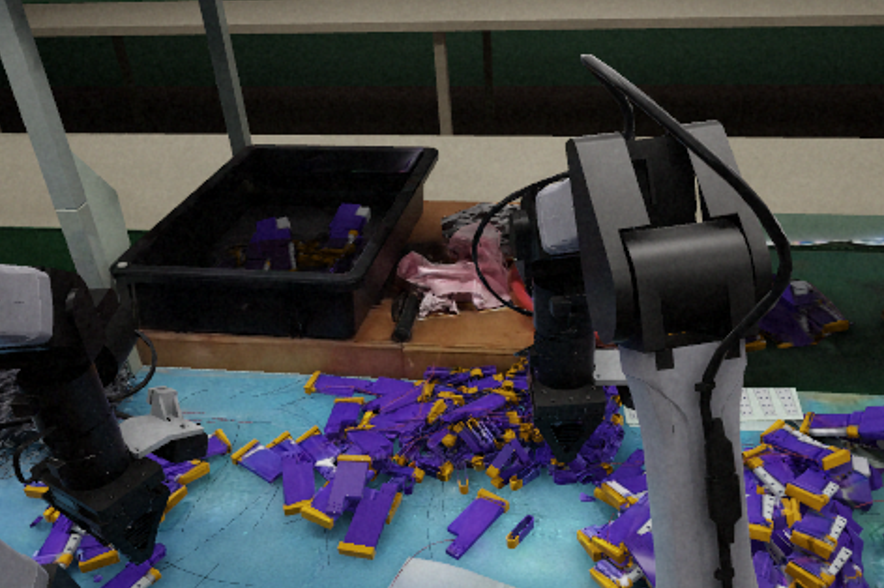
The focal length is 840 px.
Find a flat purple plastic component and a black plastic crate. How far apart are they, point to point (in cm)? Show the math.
Flat purple plastic component: at (478, 517), depth ≈ 82.9 cm
Black plastic crate: at (231, 304), depth ≈ 102.6 cm
Difference in the image plane ≈ 37.5 cm
Depth difference = 102.6 − 82.9 = 19.7 cm
Total distance = √(difference in the image plane² + depth difference²) = √(37.5² + 19.7²) = 42.4 cm
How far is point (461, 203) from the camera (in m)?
1.35
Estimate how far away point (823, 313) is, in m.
1.10
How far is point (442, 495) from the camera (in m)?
0.87
